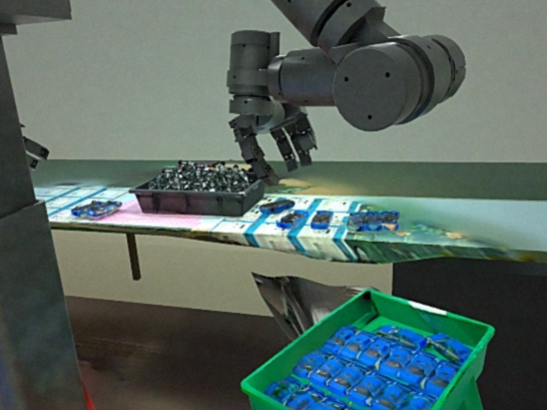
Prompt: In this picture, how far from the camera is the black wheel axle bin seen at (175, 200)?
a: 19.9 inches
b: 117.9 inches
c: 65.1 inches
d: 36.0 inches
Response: c

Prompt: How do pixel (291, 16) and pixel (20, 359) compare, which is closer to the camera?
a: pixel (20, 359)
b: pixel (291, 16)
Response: b

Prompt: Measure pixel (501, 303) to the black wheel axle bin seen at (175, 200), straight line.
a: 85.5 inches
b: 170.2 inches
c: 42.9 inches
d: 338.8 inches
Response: c

